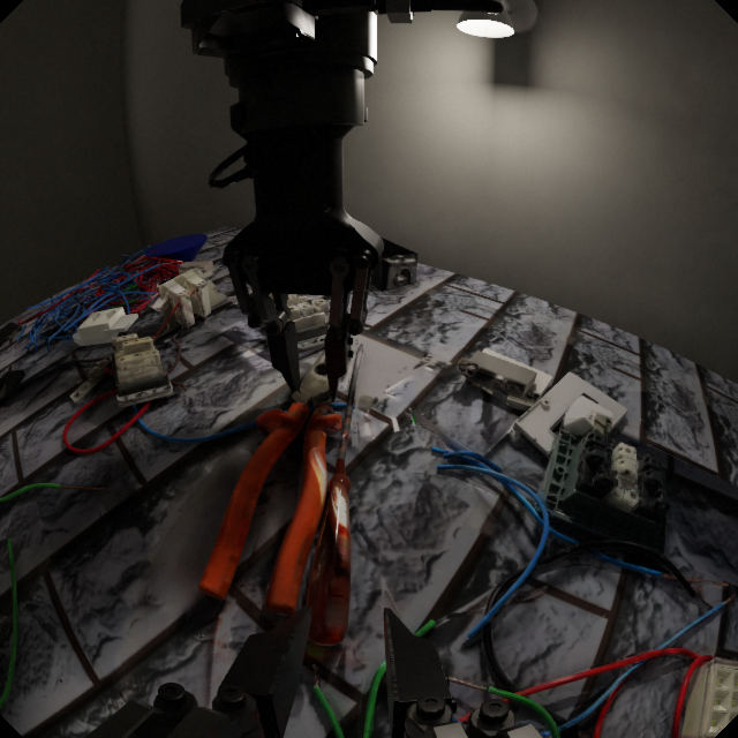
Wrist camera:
less depth (the dark red screwdriver seen at column 334, row 562 vs the white frame plate seen at column 562, row 401) - the dark red screwdriver
camera-to-orange handled pliers seen at column 251, row 482 distance - 18.4 cm
d_depth(the spot at pixel column 347, row 151, the spot at pixel column 226, row 432) - 26.5 cm
the spot at pixel column 324, row 532 depth estimate - 16.0 cm
depth at the spot at pixel column 472, row 371 - 25.6 cm
depth to the spot at pixel column 195, row 62 - 56.4 cm
